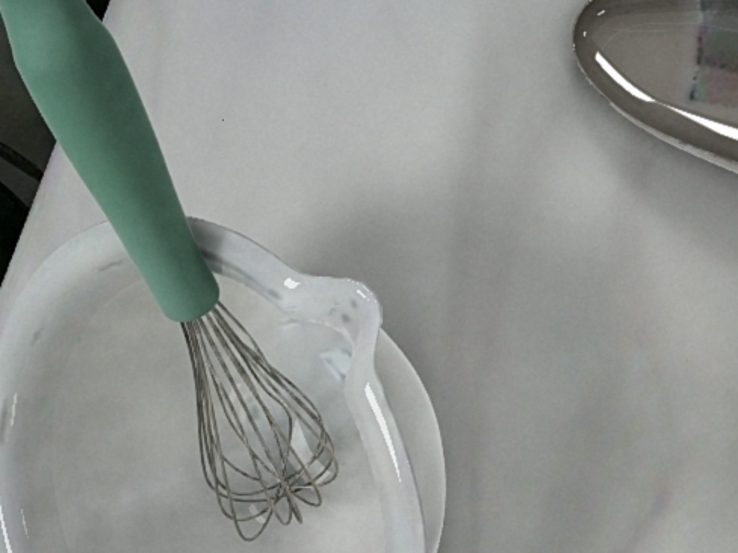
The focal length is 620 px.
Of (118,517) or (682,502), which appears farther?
(118,517)

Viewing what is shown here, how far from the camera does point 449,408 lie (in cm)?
31.0

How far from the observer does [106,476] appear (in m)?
0.313

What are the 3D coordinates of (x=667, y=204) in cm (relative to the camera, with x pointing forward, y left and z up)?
(26.1, -12.6, 3.0)

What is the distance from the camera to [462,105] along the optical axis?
306mm

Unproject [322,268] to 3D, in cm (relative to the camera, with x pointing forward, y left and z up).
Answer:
(34.6, 2.5, 0.4)

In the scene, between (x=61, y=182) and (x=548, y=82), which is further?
(x=61, y=182)

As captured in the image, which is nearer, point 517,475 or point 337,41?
point 517,475

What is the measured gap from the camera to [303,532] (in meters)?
0.335

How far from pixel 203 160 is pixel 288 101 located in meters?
0.069

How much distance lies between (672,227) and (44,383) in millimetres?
281

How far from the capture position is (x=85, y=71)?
0.158m

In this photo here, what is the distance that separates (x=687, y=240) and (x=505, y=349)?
9.2 centimetres

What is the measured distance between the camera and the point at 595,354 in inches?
10.83

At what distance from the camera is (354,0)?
1.098 ft

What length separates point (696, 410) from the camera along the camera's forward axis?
0.255m

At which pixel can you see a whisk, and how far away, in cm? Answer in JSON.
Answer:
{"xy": [114, 157], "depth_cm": 17.3}

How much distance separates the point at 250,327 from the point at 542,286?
15.2 centimetres
